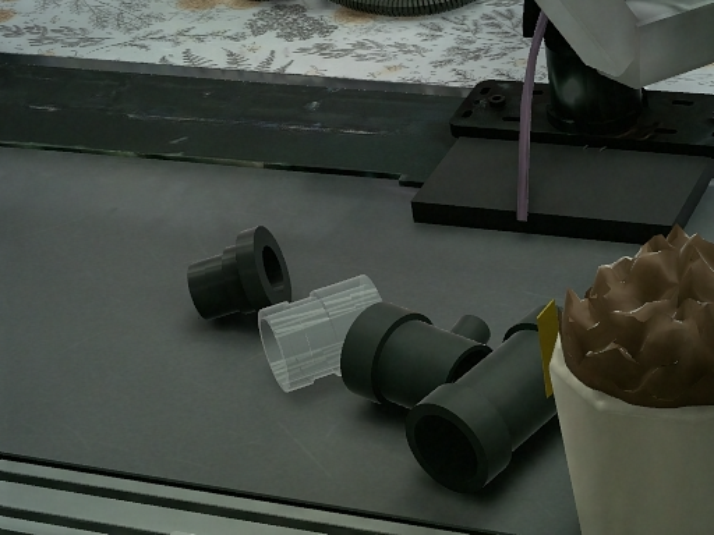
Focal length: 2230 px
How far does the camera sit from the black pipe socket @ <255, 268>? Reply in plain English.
Its depth is about 138 cm.
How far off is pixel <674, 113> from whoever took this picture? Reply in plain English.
Approximately 152 cm.
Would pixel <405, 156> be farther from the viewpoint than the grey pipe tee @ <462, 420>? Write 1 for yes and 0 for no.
1
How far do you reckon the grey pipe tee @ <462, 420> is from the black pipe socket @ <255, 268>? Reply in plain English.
Best guess: 23 cm.
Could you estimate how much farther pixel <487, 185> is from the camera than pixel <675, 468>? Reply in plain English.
by 40 cm
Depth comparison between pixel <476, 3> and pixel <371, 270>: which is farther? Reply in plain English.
Pixel <476, 3>, it's more distant.
